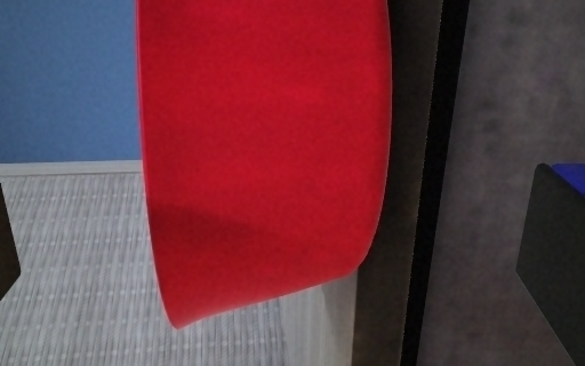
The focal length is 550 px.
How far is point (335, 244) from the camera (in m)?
0.12
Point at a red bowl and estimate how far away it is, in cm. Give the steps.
Location: (289, 166)
Edges: (143, 164), (388, 164)
Size in pixels = 388 - 143 = 245 px
Real size ≈ 4.7 cm
Distance = focal length · real size / size in pixels = 550 · 4.7 / 245 = 10.6 cm
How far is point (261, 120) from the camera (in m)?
0.10
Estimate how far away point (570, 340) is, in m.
0.07
